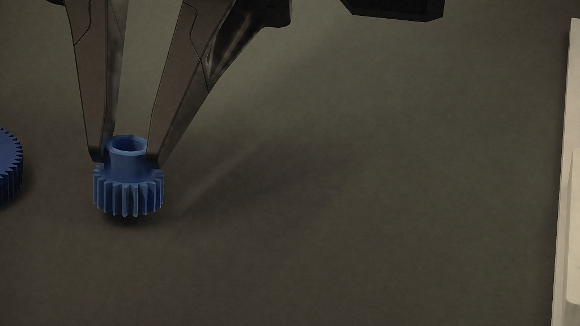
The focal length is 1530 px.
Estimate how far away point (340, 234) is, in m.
0.493
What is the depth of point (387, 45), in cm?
64.6
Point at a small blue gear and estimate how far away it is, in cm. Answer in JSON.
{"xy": [116, 183], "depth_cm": 48.2}
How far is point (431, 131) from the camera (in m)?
0.570
